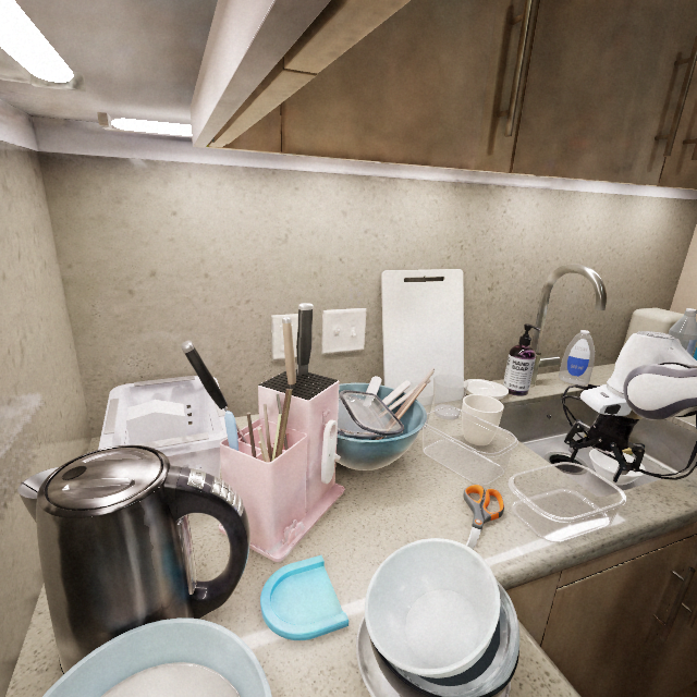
Measured from the camera, the closer of the black handled knife near x=302, y=342 and the bright blue flat lid near x=306, y=615 is the bright blue flat lid.
The distance between the lens and the cabinet door near x=606, y=630 is 88cm.
Out of the spot at x=428, y=537 and the pale bowl near x=408, y=619, the one further from the camera is the spot at x=428, y=537.
The spot at x=66, y=296 has a depth from the camera of 84cm.
